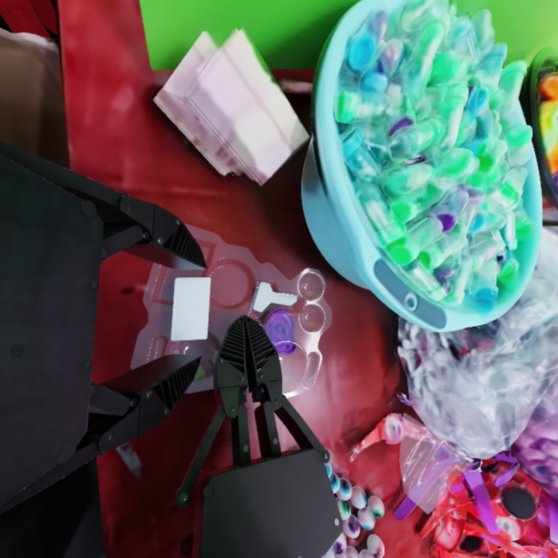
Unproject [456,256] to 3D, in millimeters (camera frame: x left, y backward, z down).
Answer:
(-149, -187, -18)

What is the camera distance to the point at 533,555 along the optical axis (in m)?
0.258

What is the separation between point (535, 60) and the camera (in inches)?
12.78

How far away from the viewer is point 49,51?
0.873 ft

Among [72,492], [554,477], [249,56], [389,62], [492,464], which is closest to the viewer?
[249,56]

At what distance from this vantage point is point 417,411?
267mm

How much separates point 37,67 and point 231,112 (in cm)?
32.6

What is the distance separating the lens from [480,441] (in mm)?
232

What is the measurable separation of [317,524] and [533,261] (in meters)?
0.327

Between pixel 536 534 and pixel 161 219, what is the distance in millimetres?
549

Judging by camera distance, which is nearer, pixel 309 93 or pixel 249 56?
pixel 249 56

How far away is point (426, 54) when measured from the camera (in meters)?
0.188

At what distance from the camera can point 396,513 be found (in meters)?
0.265

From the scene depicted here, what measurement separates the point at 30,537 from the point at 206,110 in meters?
0.687

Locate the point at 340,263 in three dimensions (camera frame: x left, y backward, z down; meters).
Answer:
(-0.065, -0.234, -0.016)

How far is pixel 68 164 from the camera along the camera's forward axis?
1.542 ft

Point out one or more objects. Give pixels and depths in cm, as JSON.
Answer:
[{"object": "small cylindrical container", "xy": [457, 202], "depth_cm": 18.7}, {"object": "white rectangular block", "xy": [184, 306], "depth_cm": 19.1}]

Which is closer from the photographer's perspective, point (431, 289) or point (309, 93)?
point (431, 289)
